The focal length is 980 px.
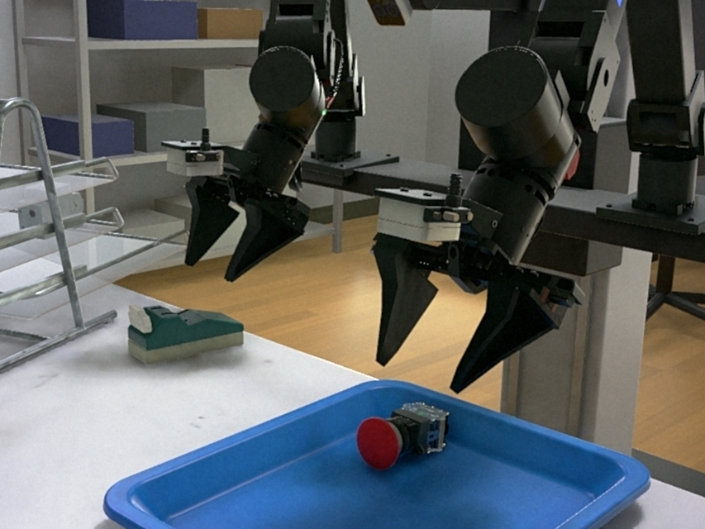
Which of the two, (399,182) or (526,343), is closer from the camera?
(526,343)

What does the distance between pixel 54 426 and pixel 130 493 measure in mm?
183

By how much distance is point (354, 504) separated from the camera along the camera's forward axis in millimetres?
668

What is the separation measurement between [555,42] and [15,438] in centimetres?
51.1

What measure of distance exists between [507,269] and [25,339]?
21.16 inches

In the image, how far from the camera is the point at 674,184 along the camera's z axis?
1.053 metres

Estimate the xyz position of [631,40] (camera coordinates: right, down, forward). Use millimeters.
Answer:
(274, -219, 962)

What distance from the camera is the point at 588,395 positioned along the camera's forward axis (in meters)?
1.432

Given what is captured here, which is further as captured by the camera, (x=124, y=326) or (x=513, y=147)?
(x=124, y=326)

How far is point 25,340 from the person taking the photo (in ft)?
3.207

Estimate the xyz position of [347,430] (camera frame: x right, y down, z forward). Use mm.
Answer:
(-4, 131, 775)

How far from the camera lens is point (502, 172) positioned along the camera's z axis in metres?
0.690

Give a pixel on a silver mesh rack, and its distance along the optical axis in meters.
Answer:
(2,277), 1.078 meters

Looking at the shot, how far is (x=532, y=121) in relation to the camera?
0.635 meters

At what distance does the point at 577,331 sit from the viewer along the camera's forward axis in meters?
1.418

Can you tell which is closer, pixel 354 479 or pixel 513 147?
pixel 513 147

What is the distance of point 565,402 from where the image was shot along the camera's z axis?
57.54 inches

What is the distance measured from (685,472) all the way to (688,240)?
29.76 inches
